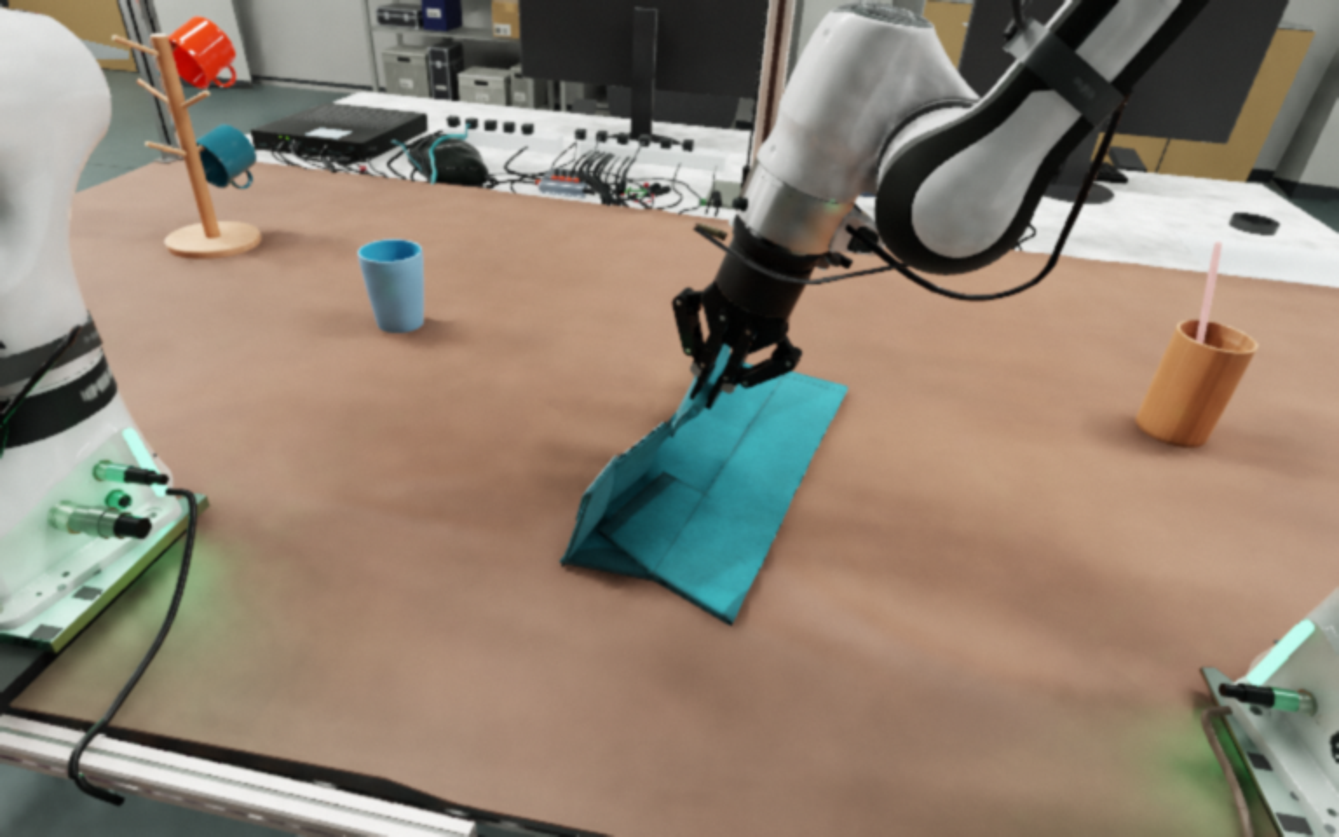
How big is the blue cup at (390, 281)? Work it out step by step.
Actual size ≈ 12.4 cm
Edges: (390, 239), (390, 333)
Size in the image = 333 - 239 = 94 px
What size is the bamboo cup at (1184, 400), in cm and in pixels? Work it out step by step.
Actual size ≈ 15.0 cm
Edges: (1164, 442), (1223, 324)
Size in the image = √((1223 - 1164)² + (442 - 324)²) = 132 px
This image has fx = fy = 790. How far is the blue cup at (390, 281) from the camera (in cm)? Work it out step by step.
Depth = focal length × actual size / size in the image = 790 × 12.4 / 94 = 104.2 cm
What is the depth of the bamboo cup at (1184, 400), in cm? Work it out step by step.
Depth = focal length × actual size / size in the image = 790 × 15.0 / 132 = 89.8 cm
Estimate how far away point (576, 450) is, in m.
0.843
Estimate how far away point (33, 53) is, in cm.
53.9
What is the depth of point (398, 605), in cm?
64.8
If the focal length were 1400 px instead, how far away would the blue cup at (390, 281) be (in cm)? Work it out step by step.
Depth = focal length × actual size / size in the image = 1400 × 12.4 / 94 = 184.7 cm
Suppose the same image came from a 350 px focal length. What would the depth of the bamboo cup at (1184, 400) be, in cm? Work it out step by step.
Depth = focal length × actual size / size in the image = 350 × 15.0 / 132 = 39.8 cm
